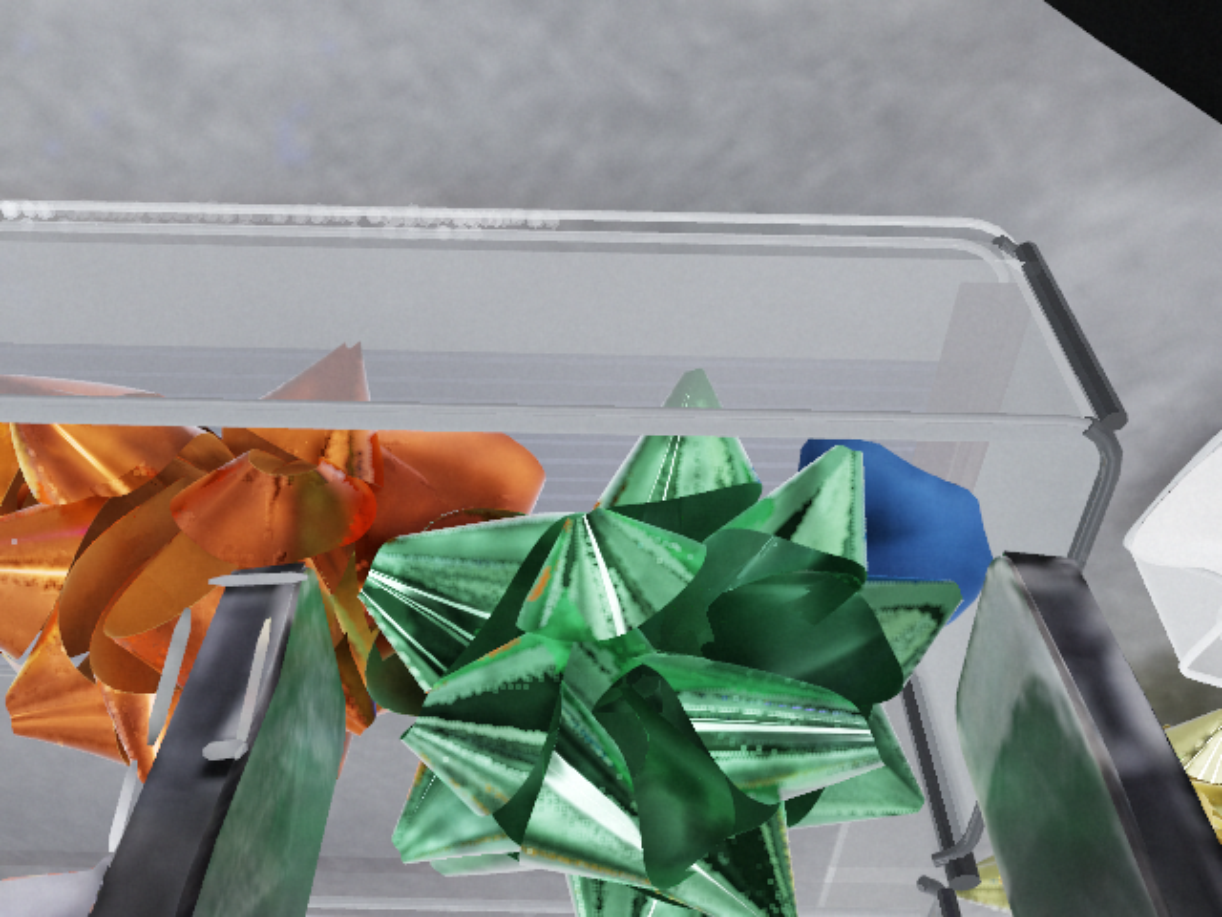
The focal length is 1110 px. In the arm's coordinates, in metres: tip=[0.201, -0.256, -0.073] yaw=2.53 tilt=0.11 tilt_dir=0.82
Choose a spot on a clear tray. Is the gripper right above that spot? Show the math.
Clear tray: at (312, 350)
Going straight down, the gripper lands at: (651, 558)
Error right in the picture ≈ -0.033 m
Error up in the picture ≈ 0.014 m
Picture right, in the arm's axes = (cos(yaw), sin(yaw)) = (cos(2.53), sin(2.53)) = (-0.819, 0.574)
Picture up, in the arm's axes = (-sin(yaw), cos(yaw)) = (-0.574, -0.819)
Move = error right * picture right + error up * picture up = -0.033 * (-0.819, 0.574) + 0.014 * (-0.574, -0.819) = (0.019, -0.030) m
Goal = tip + move = (0.201, -0.256) + (0.019, -0.030) = (0.220, -0.286) m
Distance to move = sqrt(0.019^2 + (-0.030)^2) = 0.036 m
Lined up (within 0.02 m)? 0.036 >= 0.02, so no
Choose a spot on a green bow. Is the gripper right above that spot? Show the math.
Green bow: at (669, 661)
Going straight down, the gripper lands at: (651, 558)
Error right in the picture ≈ 0.002 m
Error up in the picture ≈ -0.017 m
Picture right, in the arm's axes = (cos(yaw), sin(yaw)) = (cos(2.53), sin(2.53)) = (-0.819, 0.574)
Picture up, in the arm's axes = (-sin(yaw), cos(yaw)) = (-0.574, -0.819)
Move = error right * picture right + error up * picture up = 0.002 * (-0.819, 0.574) + (-0.017) * (-0.574, -0.819) = (0.008, 0.015) m
Goal = tip + move = (0.201, -0.256) + (0.008, 0.015) = (0.209, -0.241) m
Distance to move = sqrt(0.008^2 + 0.015^2) = 0.017 m
Lined up (within 0.02 m)? 0.017 < 0.02, so yes
